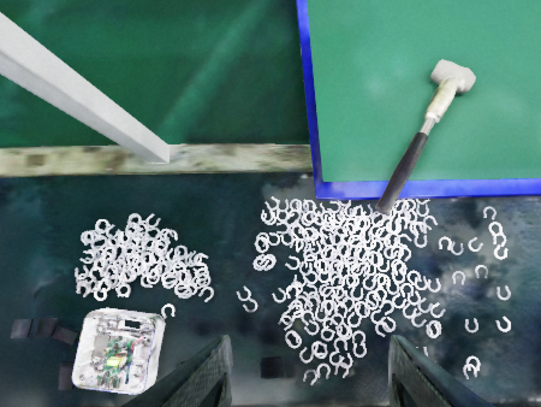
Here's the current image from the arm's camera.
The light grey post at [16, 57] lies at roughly 24 cm from the camera.
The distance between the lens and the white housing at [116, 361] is 35 cm.
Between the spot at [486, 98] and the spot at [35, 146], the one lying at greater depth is the spot at [35, 146].
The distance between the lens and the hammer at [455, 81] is 34 cm.
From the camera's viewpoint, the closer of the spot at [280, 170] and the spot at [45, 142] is the spot at [280, 170].
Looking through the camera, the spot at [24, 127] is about 50 cm away.
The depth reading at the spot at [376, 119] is 37 cm.
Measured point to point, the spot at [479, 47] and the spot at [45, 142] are 72 cm apart.
